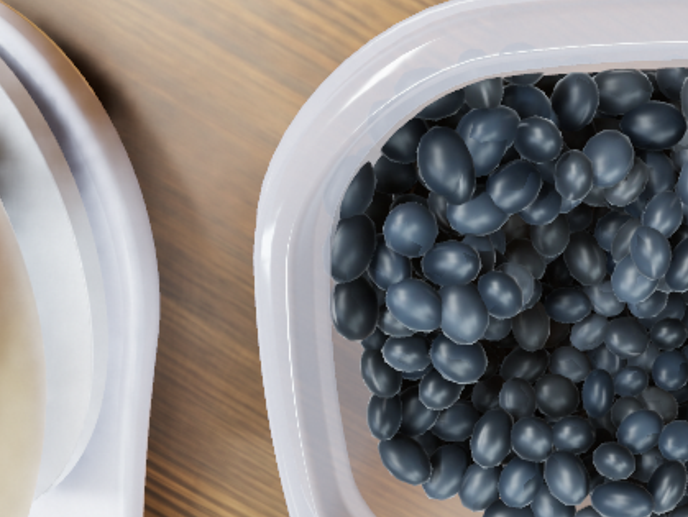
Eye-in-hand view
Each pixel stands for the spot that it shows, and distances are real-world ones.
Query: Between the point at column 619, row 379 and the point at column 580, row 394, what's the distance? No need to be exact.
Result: 1 cm
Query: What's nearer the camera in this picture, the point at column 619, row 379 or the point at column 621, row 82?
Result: the point at column 621, row 82
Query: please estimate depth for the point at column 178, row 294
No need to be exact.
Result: 21 cm
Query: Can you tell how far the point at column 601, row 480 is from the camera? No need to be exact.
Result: 15 cm
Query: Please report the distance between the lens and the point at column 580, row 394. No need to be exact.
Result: 16 cm
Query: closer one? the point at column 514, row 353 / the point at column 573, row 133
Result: the point at column 573, row 133
